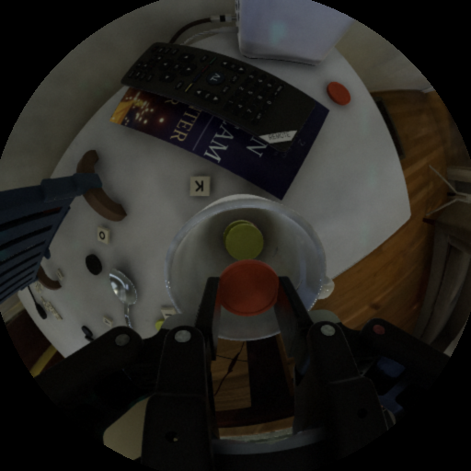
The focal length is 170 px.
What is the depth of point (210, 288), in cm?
7.2
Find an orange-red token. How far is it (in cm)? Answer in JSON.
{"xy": [336, 89], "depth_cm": 12.1}
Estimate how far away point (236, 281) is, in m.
0.081
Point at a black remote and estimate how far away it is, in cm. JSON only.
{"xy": [278, 114], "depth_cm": 9.4}
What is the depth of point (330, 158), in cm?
15.2
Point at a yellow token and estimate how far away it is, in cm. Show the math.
Position in the image: (237, 239)
Opposite edges: (225, 241), (262, 241)
Apparent size = 262 − 225 = 37 px
Actual size ≈ 3.2 cm
Distance from the camera = focal length × actual size ÷ apparent size = 170 × 3.2 ÷ 37 = 14.7 cm
